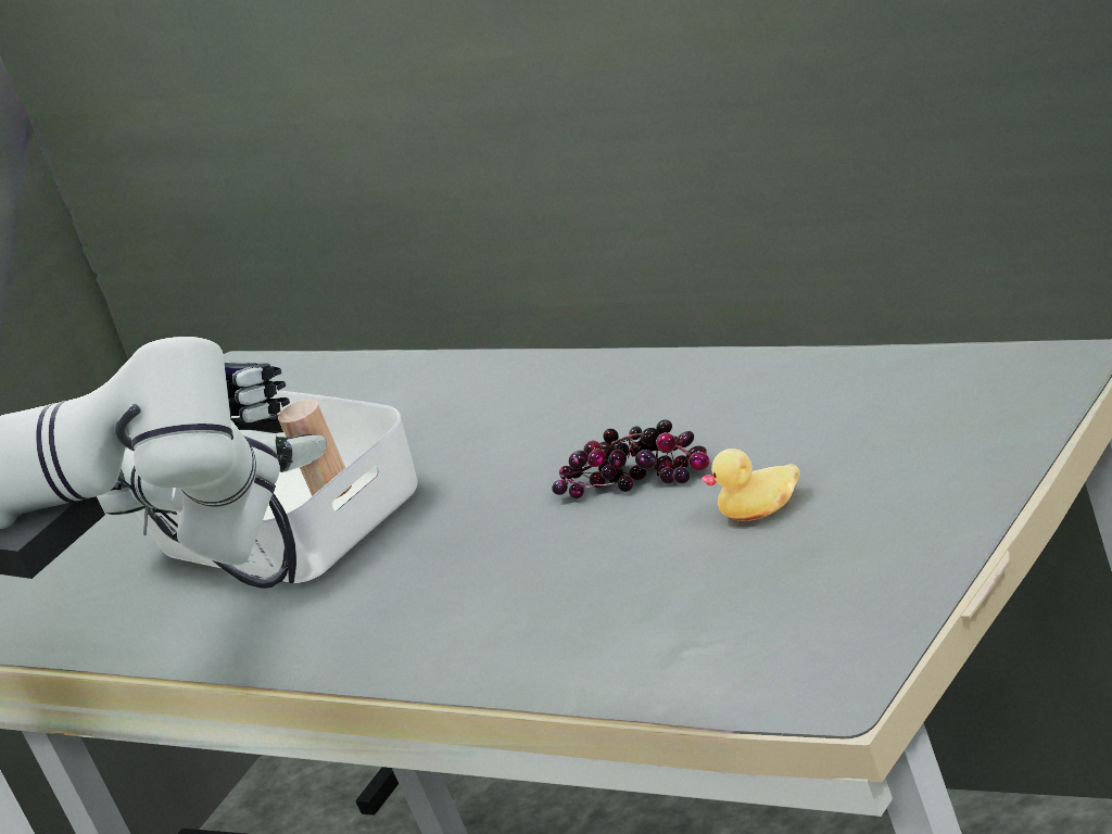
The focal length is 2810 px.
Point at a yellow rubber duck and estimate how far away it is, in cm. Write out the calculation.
Pixel: (758, 503)
Edge pixels: (703, 476), (789, 499)
Span in pixels = √((789 − 703)² + (499 − 476)²) = 89 px
True span ≈ 8.6 cm
Depth = focal length × true span ÷ span in pixels = 2810 × 8.6 ÷ 89 = 271.5 cm
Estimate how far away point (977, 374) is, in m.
2.829
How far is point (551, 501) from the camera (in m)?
2.902
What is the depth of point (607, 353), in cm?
314.8
